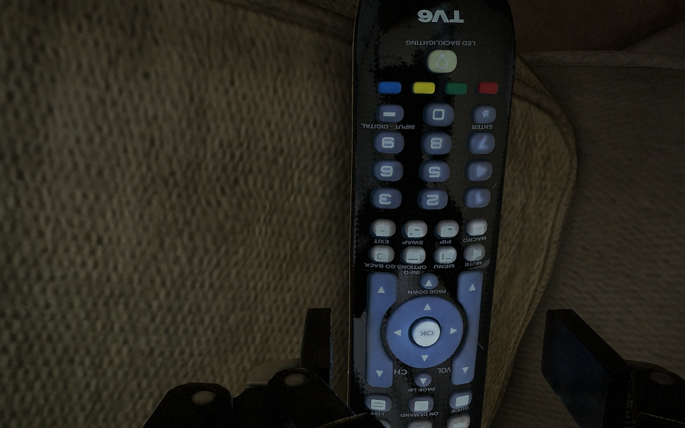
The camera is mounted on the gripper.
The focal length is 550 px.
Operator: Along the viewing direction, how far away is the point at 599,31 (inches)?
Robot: 32.9 inches.
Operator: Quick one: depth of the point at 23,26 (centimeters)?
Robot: 13.7 centimeters.
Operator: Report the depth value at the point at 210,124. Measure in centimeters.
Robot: 16.0 centimeters.
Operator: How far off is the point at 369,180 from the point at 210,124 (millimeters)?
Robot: 49 millimeters.
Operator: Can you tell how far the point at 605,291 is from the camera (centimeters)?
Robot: 22.6 centimeters.
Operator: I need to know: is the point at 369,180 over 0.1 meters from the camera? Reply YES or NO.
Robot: YES.
